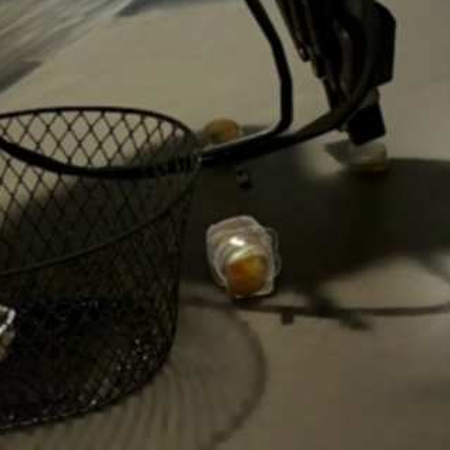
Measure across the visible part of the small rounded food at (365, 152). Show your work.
Actual size ≈ 2.4 cm
Edges: (347, 155), (387, 150)
Apparent size = √((387 − 347)² + (155 − 150)²) = 40 px
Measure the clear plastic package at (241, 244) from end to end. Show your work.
Actual size ≈ 4.3 cm
Edges: (238, 216), (248, 295)
Apparent size = √((248 − 238)² + (295 − 216)²) = 80 px
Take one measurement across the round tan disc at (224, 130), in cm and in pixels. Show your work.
Actual size ≈ 2.3 cm
Edges: (203, 130), (238, 130)
Apparent size = 238 − 203 = 35 px
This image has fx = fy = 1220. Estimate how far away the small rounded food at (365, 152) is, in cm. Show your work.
Depth = focal length × actual size ÷ apparent size = 1220 × 2.4 ÷ 40 = 73.2 cm
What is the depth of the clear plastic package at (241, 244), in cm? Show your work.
Depth = focal length × actual size ÷ apparent size = 1220 × 4.3 ÷ 80 = 65.6 cm
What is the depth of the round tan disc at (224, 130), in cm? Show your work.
Depth = focal length × actual size ÷ apparent size = 1220 × 2.3 ÷ 35 = 80.2 cm
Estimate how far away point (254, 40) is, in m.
1.035
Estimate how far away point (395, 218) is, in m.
0.710
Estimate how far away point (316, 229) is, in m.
0.712
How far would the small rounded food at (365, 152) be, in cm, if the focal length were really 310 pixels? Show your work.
Depth = focal length × actual size ÷ apparent size = 310 × 2.4 ÷ 40 = 18.6 cm
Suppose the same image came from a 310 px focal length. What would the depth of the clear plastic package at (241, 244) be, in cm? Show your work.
Depth = focal length × actual size ÷ apparent size = 310 × 4.3 ÷ 80 = 16.7 cm
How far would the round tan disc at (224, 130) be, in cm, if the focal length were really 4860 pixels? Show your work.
Depth = focal length × actual size ÷ apparent size = 4860 × 2.3 ÷ 35 = 319.4 cm
